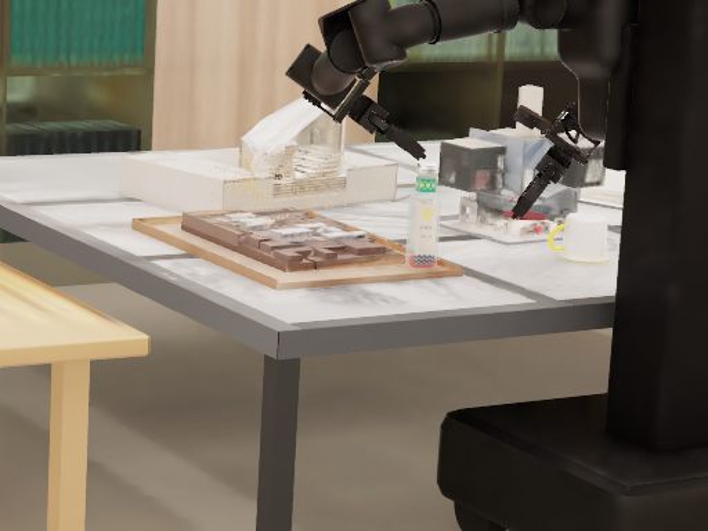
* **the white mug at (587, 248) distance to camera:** 4.5 metres
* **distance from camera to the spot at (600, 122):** 4.1 metres
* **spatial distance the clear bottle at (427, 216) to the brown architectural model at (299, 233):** 0.3 metres
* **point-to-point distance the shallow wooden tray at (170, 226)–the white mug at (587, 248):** 0.9 metres
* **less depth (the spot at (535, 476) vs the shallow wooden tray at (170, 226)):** the spot at (535, 476)
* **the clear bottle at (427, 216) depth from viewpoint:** 4.3 metres
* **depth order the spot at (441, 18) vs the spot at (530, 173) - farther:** the spot at (530, 173)
